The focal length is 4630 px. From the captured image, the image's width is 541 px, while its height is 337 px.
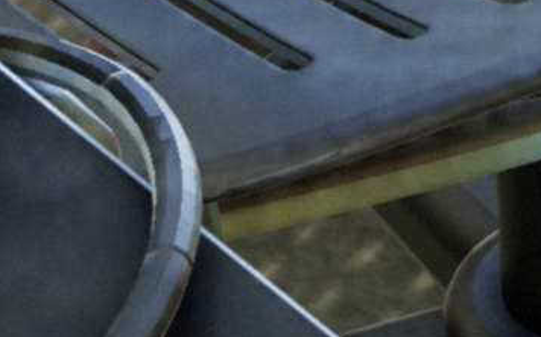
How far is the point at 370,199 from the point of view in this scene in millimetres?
1024

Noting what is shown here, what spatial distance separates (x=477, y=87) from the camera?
0.998 meters

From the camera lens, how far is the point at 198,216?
1.881 feet

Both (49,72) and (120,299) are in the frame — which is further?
(49,72)

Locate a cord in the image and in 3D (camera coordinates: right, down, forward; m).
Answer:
(172, 195), at (-0.012, 0.003, 0.574)

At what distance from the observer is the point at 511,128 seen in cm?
102.8

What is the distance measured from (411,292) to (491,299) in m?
0.259

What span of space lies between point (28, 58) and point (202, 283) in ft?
0.184

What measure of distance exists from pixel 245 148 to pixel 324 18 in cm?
5.4

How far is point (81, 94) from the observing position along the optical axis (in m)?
0.608

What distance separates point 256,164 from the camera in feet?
3.249

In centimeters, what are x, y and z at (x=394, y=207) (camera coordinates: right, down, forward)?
(4.0, 1.2, 149.0)

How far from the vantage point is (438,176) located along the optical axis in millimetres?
1026

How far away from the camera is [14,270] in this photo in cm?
58.0

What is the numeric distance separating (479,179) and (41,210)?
2.897 feet

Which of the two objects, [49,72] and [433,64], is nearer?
[49,72]

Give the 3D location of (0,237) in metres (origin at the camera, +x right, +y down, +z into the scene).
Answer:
(-0.034, 0.009, 0.585)
